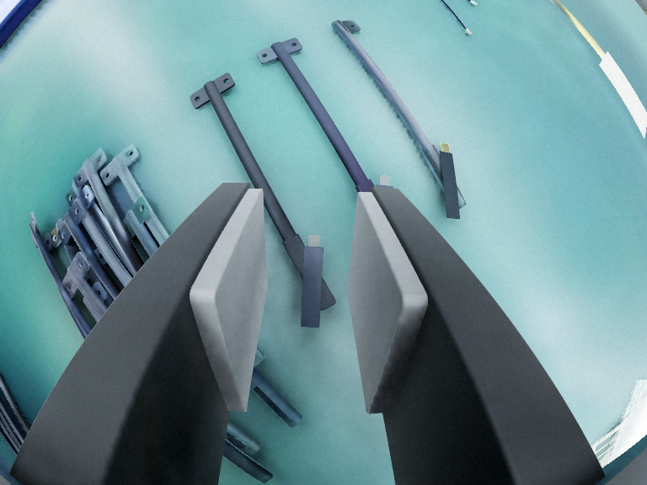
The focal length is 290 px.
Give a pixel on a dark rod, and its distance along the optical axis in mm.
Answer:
(286, 227), 88 mm

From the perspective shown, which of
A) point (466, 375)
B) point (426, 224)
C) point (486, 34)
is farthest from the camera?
point (486, 34)

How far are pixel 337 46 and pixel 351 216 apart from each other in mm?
73

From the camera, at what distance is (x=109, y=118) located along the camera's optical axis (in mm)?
92

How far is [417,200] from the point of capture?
96 mm

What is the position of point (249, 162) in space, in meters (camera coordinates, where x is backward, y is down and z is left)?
(-0.090, -0.026, 0.024)

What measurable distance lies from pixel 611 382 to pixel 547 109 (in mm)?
165

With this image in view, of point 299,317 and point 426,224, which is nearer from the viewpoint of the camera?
point 426,224

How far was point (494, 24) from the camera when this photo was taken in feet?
0.36

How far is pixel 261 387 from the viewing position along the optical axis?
0.08m

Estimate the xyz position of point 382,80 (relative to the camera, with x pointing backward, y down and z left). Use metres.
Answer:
(-0.095, -0.061, -0.022)

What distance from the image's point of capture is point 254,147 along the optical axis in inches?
3.71

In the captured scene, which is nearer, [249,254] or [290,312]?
[249,254]

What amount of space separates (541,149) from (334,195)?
102mm

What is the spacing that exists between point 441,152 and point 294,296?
0.07 m

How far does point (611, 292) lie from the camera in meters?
0.10

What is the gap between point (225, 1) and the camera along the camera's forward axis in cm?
10.0

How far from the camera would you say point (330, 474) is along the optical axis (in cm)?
8.6
